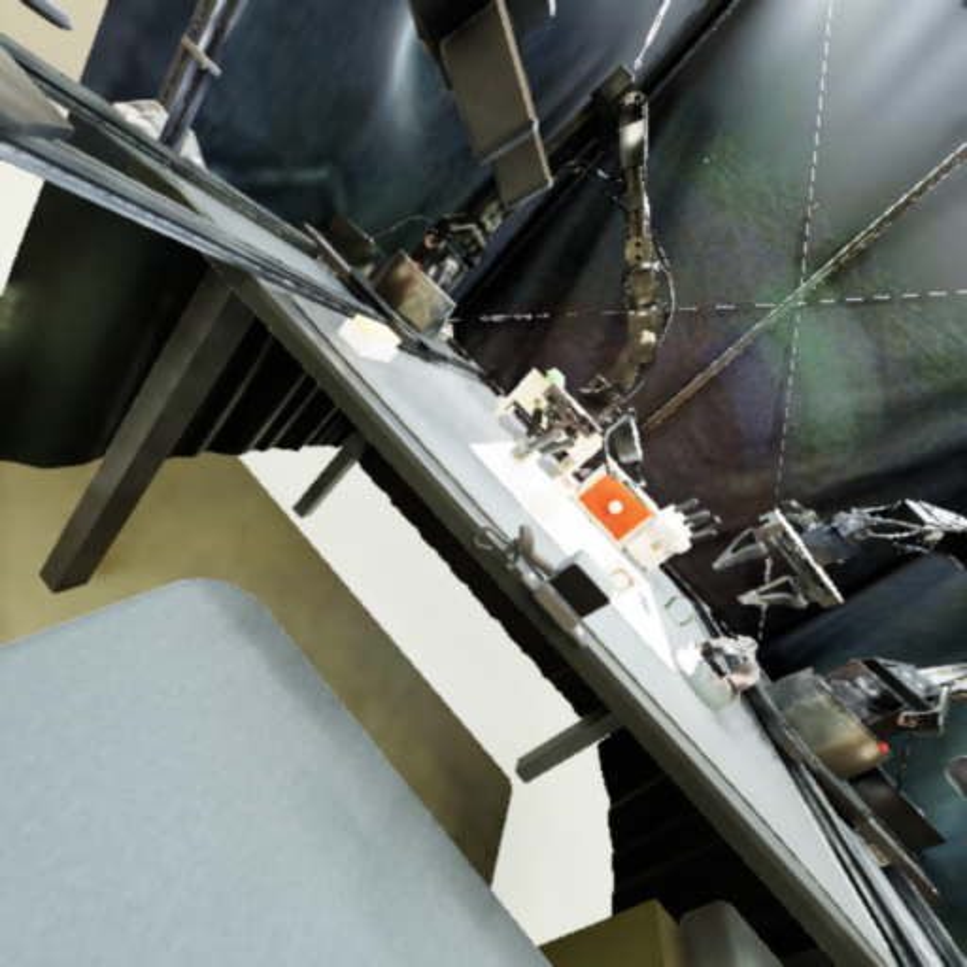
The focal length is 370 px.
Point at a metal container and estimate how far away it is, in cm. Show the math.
Location: (705, 675)
Edges: (700, 644), (740, 697)
Span in pixels = √((740 − 700)² + (697 − 644)²) = 66 px
Physical span ≈ 7.8 cm
Depth = focal length × physical span / span in pixels = 370 × 7.8 / 66 = 43.7 cm
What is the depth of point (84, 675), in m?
0.21
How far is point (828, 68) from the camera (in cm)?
78.9
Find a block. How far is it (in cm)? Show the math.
Location: (348, 335)
Edges: (341, 328), (390, 359)
Span in pixels = √((390 − 341)² + (359 − 328)²) = 58 px
Physical span ≈ 7.1 cm
Depth = focal length × physical span / span in pixels = 370 × 7.1 / 58 = 45.3 cm
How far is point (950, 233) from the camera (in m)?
0.77
